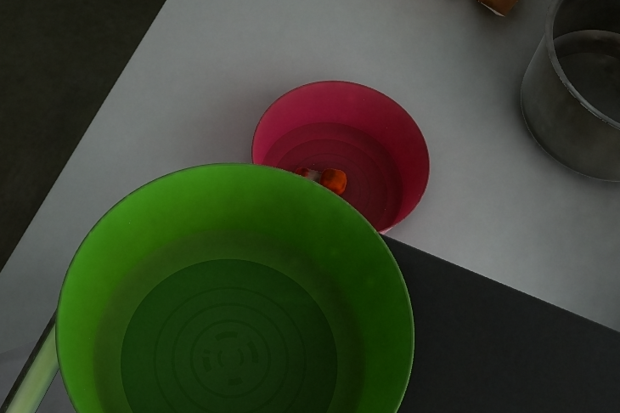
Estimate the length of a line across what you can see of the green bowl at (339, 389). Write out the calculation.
Real size ≈ 12.1 cm
Edges: (55, 334), (414, 334)
Size in pixels = 414 − 55 = 359 px
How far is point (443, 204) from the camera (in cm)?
58.2
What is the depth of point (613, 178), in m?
0.59
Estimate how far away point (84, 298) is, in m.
0.28
